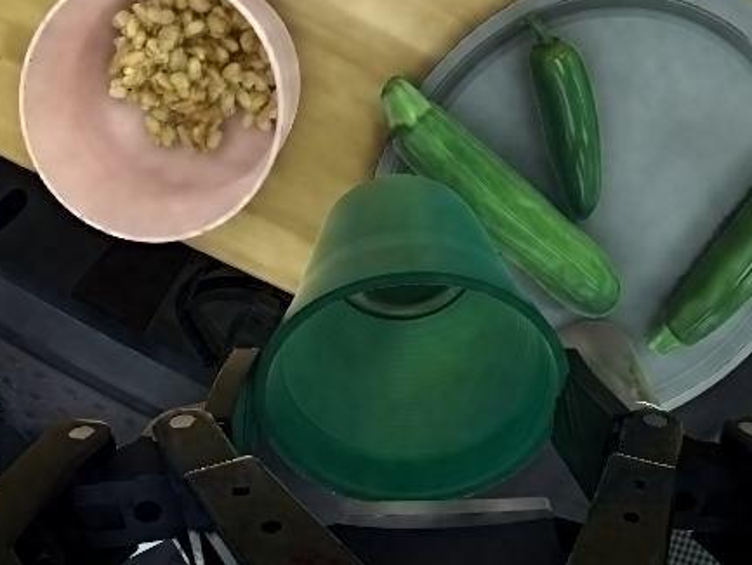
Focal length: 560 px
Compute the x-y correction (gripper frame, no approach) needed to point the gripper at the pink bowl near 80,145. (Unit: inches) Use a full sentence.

In the gripper's frame, pointing the fingers straight at the pink bowl near 80,145 calls for a shift of 6.3 in left and 2.6 in up.

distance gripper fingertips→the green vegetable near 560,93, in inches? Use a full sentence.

The green vegetable near 560,93 sits 7.5 in from the gripper's fingertips.

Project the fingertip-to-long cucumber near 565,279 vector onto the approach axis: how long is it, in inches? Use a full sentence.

The long cucumber near 565,279 lies ahead of the gripper tips, along the gripper axis, by 6.3 in.

